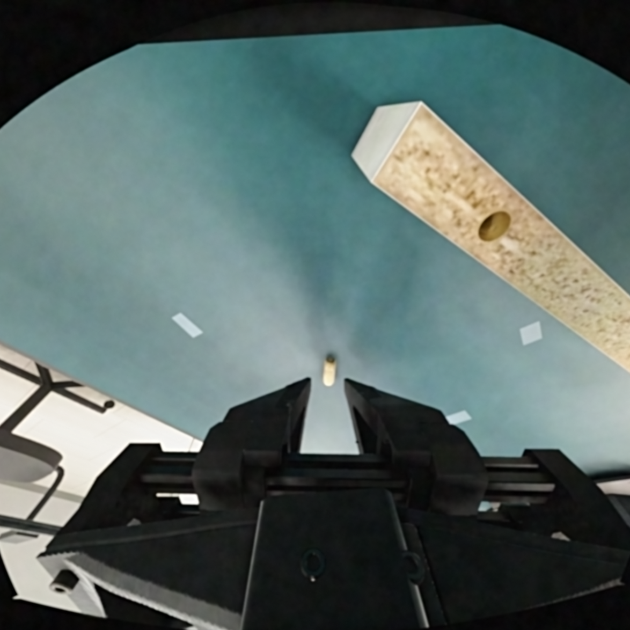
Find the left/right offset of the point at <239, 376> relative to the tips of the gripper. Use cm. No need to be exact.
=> left 7 cm
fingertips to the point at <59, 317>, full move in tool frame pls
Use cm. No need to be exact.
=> left 18 cm / up 4 cm / forward 1 cm
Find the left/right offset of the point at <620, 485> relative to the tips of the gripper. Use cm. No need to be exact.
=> right 31 cm
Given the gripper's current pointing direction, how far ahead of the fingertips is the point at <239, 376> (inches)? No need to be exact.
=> 1 in
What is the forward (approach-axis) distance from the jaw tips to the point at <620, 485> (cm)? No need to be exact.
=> 4 cm
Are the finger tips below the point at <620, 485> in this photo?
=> no
